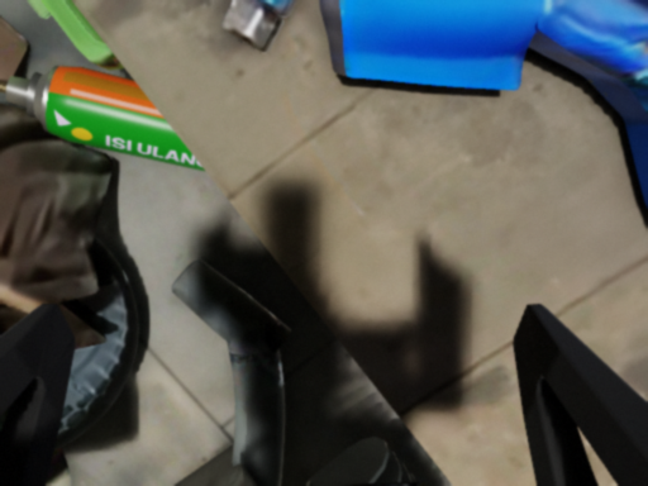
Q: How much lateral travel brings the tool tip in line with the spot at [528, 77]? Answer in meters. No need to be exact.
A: My estimate is 0.10 meters to the right.
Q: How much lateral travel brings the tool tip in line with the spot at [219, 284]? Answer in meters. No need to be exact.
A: My estimate is 0.08 meters to the left.
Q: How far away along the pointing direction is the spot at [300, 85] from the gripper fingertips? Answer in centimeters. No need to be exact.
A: Approx. 15 centimeters.
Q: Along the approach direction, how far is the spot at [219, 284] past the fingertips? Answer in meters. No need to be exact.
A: Around 0.23 meters forward.
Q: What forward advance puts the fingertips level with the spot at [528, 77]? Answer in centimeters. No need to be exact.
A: 15 centimeters more.
